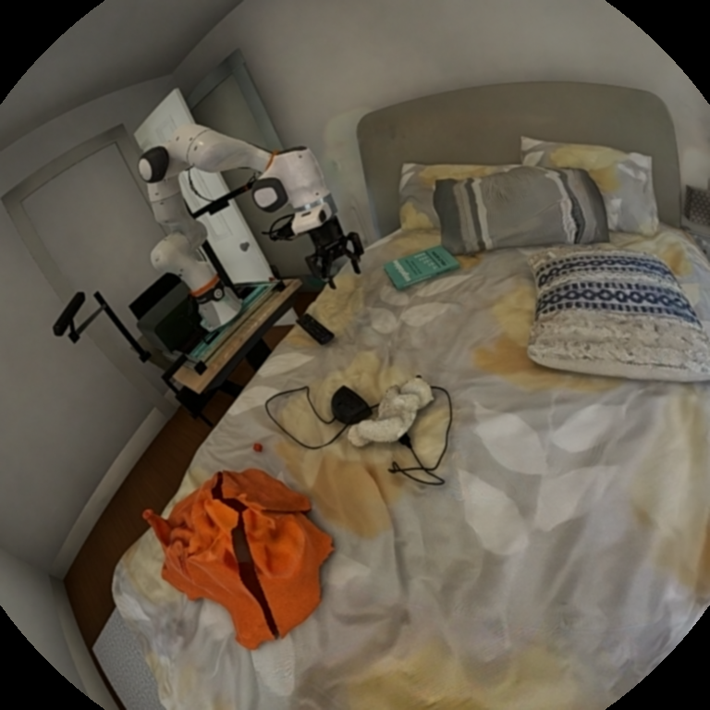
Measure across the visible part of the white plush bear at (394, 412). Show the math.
Real size ≈ 18.6 cm
Edge pixels: (362, 446), (426, 381)
Apparent size = √((426 − 362)² + (446 − 381)²) = 91 px
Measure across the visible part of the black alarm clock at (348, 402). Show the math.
Real size ≈ 7.0 cm
Edge pixels: (335, 416), (357, 394)
Apparent size = √((357 − 335)² + (416 − 394)²) = 31 px
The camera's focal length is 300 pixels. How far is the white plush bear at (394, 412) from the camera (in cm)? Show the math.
Distance = focal length × real size / apparent size = 300 × 18.6 / 91 = 61.3 cm
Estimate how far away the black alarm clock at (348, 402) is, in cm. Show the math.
Distance = focal length × real size / apparent size = 300 × 7.0 / 31 = 67.7 cm
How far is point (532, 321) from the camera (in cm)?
68.9
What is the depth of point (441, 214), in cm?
103.1
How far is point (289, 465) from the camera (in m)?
0.62
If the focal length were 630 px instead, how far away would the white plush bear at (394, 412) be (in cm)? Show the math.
Distance = focal length × real size / apparent size = 630 × 18.6 / 91 = 128.8 cm
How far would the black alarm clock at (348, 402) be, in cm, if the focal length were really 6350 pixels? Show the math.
Distance = focal length × real size / apparent size = 6350 × 7.0 / 31 = 1433.9 cm
